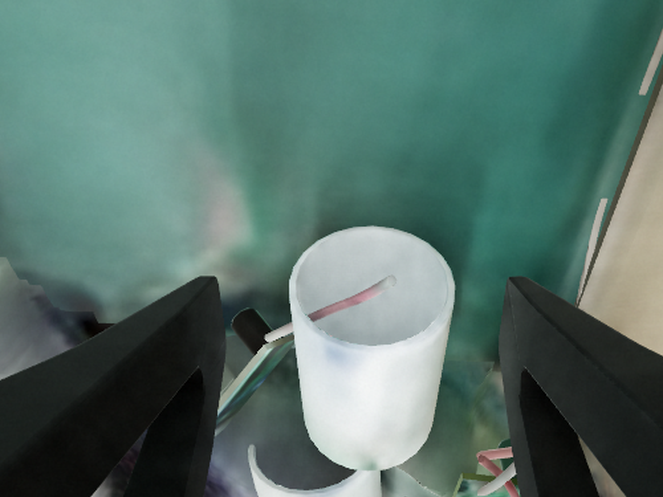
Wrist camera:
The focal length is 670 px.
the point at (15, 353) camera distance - 5.4 in
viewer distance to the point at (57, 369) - 2.6 in
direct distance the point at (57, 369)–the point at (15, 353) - 3.2 in
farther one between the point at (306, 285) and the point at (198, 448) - the point at (306, 285)
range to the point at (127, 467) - 6.1 in
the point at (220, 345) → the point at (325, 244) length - 1.0 in
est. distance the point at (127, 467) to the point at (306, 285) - 2.8 in
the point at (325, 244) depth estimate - 4.6 in
